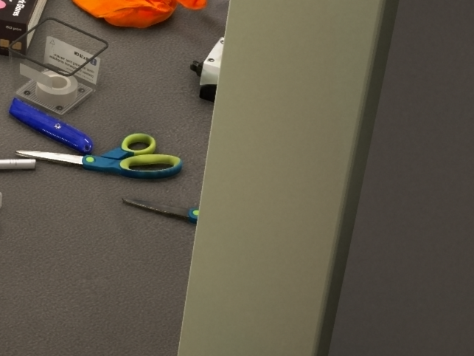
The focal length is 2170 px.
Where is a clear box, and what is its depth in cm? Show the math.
Pixel: (31, 55)
Opposite edges: (8, 45), (97, 85)
Apparent span = √((97 - 8)² + (85 - 45)²) = 98 px
Physical span ≈ 13.2 cm
Distance from the camera = focal length · physical span / apparent span = 2170 · 13.2 / 98 = 292.3 cm
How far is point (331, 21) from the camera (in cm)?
132.2
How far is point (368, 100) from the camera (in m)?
1.324
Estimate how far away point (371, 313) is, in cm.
139.6
